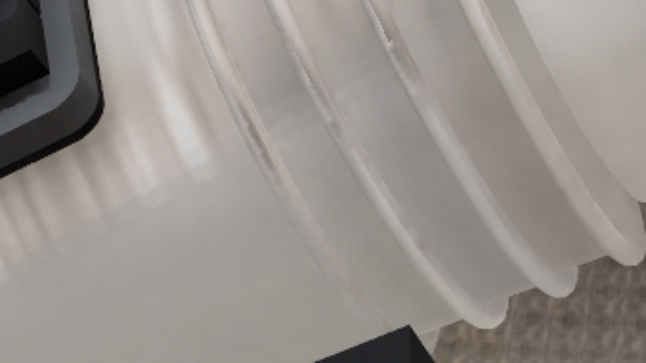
Q1. Camera distance of the spot at pixel (x=541, y=23) in centimetres?
A1. approx. 42.9 cm

Q2. Find the depth of the spot at pixel (x=572, y=216). Use centimetres.
A2. approx. 43.3 cm

Q3. Can you tell how far the spot at pixel (x=299, y=125) is from the camera in centimetres?
A3. approx. 42.4 cm

Q4. Give me the range from the camera to the spot at pixel (x=341, y=180). Use centimetres.
A4. approx. 42.5 cm

Q5. What's the distance from my viewpoint to the spot at pixel (x=27, y=98) in centimetres?
A5. approx. 42.4 cm

Q6. What is the distance between the camera and the spot at pixel (x=602, y=153) in centimetres?
A6. approx. 43.5 cm

Q7. Is distance camera to the spot at pixel (x=473, y=130) smaller than 54 cm?
A7. yes

